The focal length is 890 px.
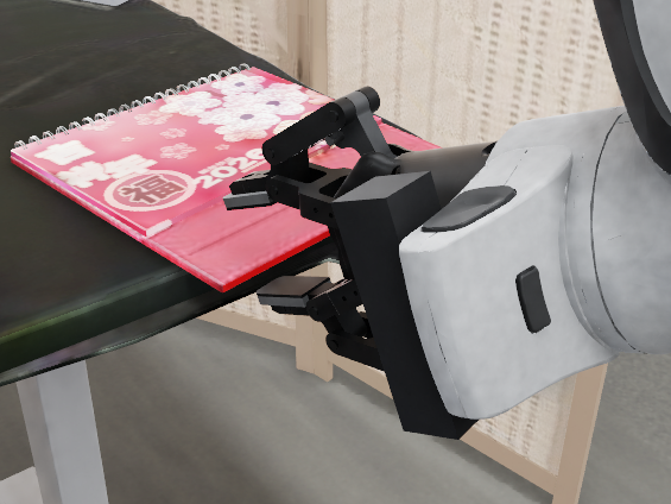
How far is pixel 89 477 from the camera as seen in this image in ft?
3.08

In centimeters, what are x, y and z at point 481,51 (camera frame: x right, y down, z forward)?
(17.2, -23.6, 104.6)

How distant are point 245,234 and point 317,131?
0.430ft

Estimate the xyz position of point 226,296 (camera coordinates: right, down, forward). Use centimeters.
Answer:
(-6.1, 2.5, 49.5)

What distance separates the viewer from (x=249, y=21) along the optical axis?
1.25 m

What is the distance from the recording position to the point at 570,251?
0.29 metres

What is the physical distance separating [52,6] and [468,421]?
0.68 metres

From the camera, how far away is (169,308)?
1.590 ft

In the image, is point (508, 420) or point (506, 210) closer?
point (506, 210)

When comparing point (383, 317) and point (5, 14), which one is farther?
point (5, 14)

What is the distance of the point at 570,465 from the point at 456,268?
1032 mm

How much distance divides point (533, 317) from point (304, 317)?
1.21 meters

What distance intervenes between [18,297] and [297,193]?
0.522ft

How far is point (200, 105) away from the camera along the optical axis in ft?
2.09

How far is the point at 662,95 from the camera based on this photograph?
24.1cm

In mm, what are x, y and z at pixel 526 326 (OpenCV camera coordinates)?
(62, 24, 286)

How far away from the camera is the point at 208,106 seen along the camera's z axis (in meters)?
0.64

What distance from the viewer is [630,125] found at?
28.7cm

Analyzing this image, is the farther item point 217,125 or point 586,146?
point 217,125

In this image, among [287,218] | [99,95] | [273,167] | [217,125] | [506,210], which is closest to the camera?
[506,210]

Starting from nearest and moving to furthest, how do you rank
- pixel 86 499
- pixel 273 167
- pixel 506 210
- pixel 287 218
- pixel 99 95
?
pixel 506 210, pixel 273 167, pixel 287 218, pixel 99 95, pixel 86 499

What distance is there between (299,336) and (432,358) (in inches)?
48.68

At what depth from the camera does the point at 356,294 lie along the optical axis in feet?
1.33
